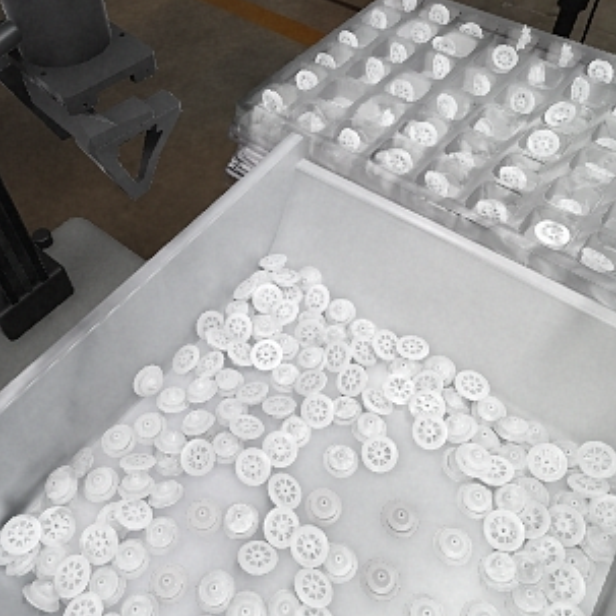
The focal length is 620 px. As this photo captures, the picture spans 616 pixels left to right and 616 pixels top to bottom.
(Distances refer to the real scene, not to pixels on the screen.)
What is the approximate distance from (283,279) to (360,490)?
0.651 feet

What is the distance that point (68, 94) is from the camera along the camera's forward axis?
0.335m

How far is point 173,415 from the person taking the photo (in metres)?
0.523

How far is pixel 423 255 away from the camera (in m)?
0.542

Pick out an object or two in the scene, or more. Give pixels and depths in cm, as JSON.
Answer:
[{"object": "white plastic wheel", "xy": [405, 517], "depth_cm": 47.0}, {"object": "loose wheel", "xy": [244, 606], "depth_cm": 43.2}]

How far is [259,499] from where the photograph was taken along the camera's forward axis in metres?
0.486

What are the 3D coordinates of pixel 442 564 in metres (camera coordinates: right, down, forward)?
(0.094, 0.182, 0.464)

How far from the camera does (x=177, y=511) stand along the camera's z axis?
18.83 inches

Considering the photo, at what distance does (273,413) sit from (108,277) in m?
0.860

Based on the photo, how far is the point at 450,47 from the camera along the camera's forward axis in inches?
26.60

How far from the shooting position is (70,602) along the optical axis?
1.417ft

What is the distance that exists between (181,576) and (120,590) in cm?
4.4

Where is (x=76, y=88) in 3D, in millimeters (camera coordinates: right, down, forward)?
(-132, -125, 339)

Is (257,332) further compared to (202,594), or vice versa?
(257,332)

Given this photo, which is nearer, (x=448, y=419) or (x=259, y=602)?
(x=259, y=602)

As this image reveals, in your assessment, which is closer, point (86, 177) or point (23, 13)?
point (23, 13)

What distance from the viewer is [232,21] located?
2.193 metres

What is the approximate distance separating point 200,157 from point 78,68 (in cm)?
146.5
